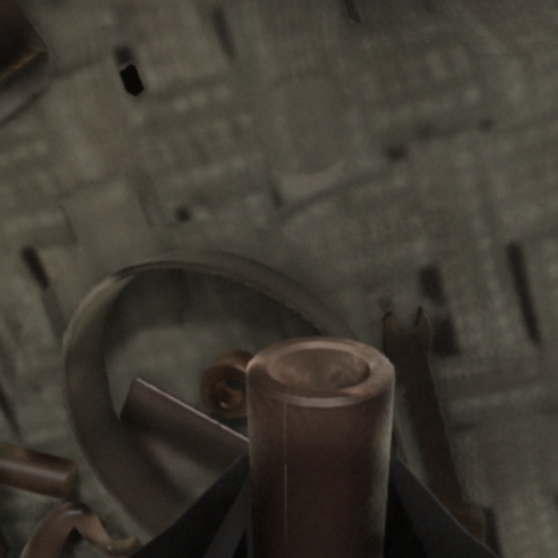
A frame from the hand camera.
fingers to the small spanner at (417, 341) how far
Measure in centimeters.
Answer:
9.7 centimetres
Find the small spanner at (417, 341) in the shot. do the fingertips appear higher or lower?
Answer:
Lower
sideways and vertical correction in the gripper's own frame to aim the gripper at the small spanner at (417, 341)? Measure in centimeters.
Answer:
3.5 centimetres to the right, then 1.5 centimetres down
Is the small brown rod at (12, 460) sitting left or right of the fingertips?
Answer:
Left
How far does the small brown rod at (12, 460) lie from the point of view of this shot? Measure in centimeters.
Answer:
21.1 centimetres
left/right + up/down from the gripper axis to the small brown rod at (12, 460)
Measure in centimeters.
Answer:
12.5 centimetres to the left, then 6.3 centimetres down
